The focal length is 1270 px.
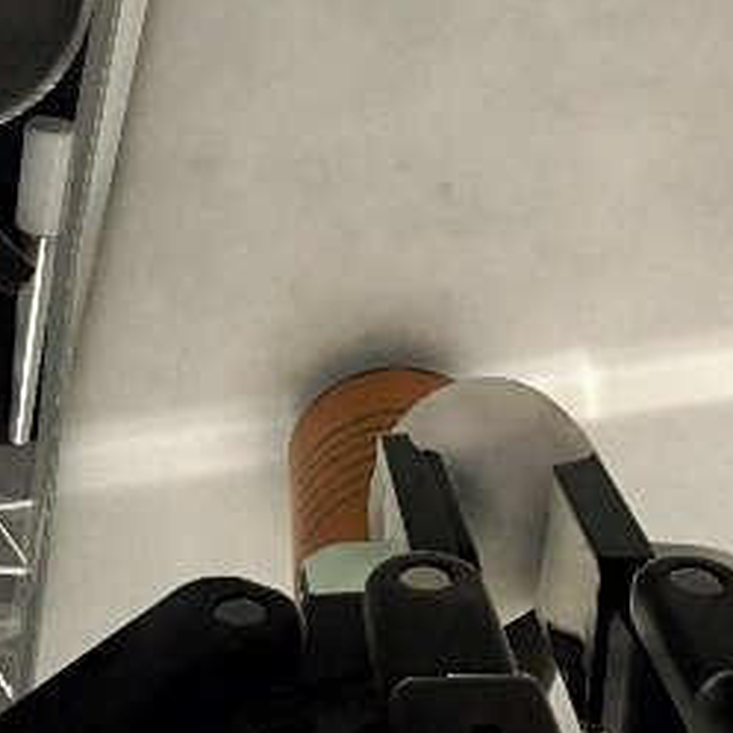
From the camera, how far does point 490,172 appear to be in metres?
0.264

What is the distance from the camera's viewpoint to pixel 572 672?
0.149m

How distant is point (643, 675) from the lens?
0.129 metres

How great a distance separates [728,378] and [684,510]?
0.119 feet

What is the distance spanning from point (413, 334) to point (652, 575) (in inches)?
6.12

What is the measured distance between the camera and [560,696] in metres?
0.335

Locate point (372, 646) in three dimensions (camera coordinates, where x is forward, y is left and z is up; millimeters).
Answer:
(118, 0, -26)

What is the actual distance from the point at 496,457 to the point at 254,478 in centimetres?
14.3

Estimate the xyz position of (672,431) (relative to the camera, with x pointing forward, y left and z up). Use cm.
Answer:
(29.9, -7.0, -1.5)

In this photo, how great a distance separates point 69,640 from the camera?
0.314 meters

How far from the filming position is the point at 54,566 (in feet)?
0.994

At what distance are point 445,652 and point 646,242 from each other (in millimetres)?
177

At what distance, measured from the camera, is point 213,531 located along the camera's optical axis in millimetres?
302

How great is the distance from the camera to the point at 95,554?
0.302 meters

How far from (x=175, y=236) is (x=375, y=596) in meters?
0.156

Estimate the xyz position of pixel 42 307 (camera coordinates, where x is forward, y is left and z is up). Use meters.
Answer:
(0.246, 0.064, 0.012)

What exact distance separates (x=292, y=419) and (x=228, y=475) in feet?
0.069

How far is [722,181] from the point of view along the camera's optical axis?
270 millimetres
